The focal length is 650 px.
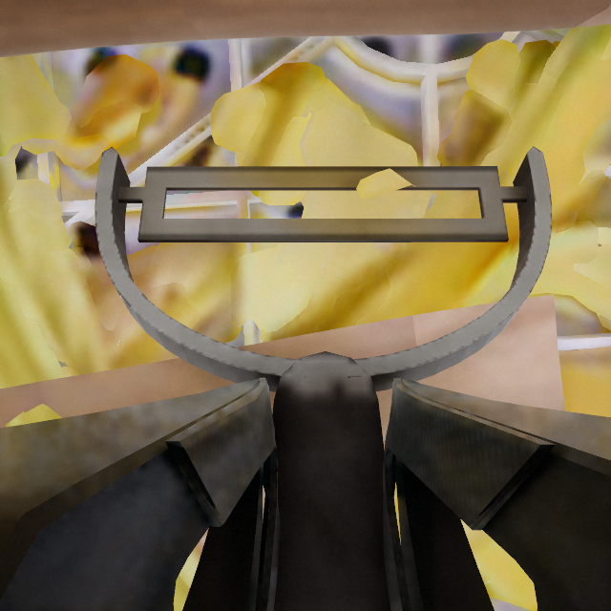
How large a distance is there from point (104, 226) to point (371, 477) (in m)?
0.062

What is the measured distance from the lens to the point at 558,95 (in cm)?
14.2

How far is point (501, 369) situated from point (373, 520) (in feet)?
0.202

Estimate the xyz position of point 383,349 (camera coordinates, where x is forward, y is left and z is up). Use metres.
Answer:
(0.141, -0.017, -0.010)

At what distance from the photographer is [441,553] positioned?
0.081 metres

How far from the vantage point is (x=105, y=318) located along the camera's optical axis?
14.2 cm

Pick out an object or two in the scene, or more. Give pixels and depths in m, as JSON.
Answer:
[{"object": "peeler", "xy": [315, 395], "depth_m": 0.099}]

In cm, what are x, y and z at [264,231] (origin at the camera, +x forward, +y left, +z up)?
(11.6, 0.7, 1.3)

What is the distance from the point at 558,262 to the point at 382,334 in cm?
4.3

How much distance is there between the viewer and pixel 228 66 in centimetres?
14.7

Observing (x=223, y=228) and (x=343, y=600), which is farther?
(x=223, y=228)

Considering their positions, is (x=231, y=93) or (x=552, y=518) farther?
(x=231, y=93)

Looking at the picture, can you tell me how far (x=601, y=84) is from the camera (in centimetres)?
14.2

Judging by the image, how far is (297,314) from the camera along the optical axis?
0.141 m

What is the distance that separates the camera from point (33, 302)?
0.464 ft

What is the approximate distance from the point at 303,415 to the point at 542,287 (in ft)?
0.239

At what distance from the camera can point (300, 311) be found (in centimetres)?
14.1

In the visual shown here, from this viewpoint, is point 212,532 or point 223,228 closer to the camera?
point 212,532
